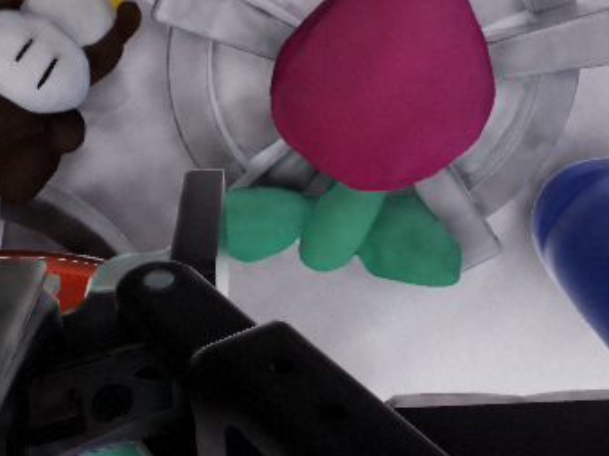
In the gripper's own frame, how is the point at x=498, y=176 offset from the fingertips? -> 0.050m right; 0.048m down; 0.111m forward
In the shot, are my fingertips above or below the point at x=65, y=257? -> Above
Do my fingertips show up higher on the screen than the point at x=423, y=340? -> Yep
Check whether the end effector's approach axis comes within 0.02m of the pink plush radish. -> Yep
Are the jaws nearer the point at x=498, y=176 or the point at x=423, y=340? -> point at x=498, y=176
